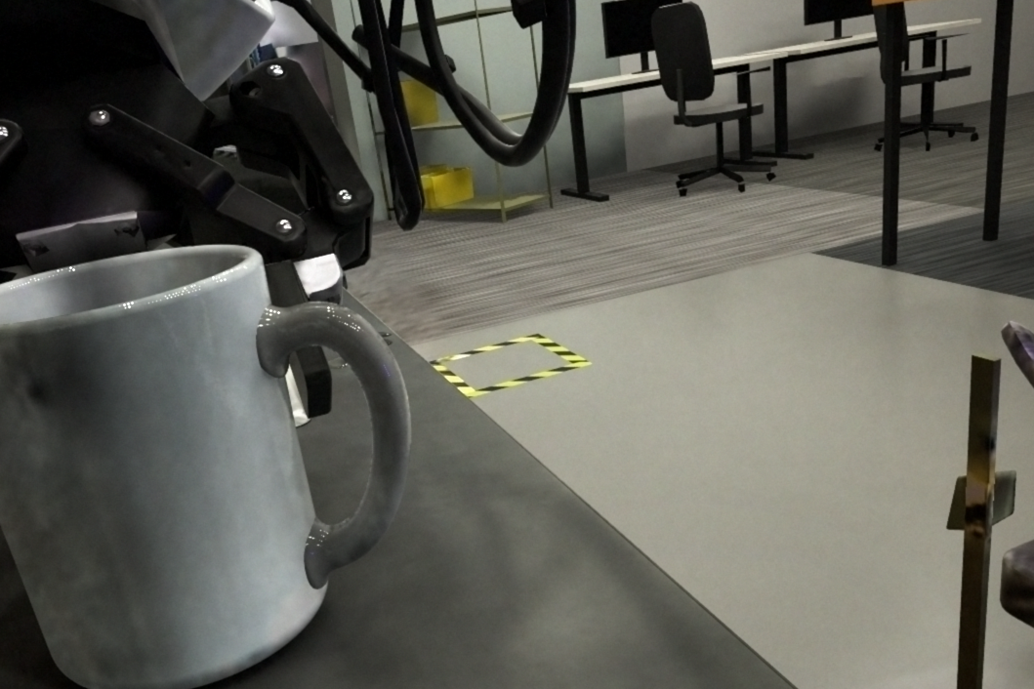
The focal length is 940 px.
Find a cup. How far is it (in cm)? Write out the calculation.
Pixel: (177, 372)
Opposite edges: (0, 526), (396, 361)
Apparent size = √((396 - 0)² + (526 - 361)²) = 429 px
True size ≈ 9.2 cm
Depth = focal length × true size / apparent size = 940 × 9.2 / 429 = 20.2 cm
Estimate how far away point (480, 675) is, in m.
0.208
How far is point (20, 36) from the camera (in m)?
0.245
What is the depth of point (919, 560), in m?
1.783
